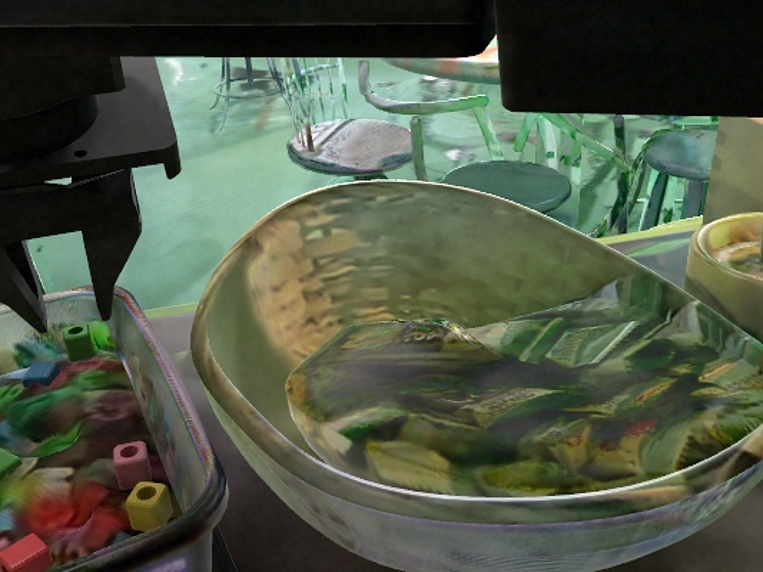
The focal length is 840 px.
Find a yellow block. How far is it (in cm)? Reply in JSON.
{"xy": [149, 512], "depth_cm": 26.6}
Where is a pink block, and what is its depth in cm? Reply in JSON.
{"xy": [133, 469], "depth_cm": 28.5}
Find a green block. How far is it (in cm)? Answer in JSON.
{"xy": [76, 350], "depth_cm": 35.8}
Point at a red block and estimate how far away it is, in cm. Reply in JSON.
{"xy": [29, 548], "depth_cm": 25.3}
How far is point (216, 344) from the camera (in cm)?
35.2
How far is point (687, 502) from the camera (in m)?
0.240
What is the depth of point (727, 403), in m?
0.269
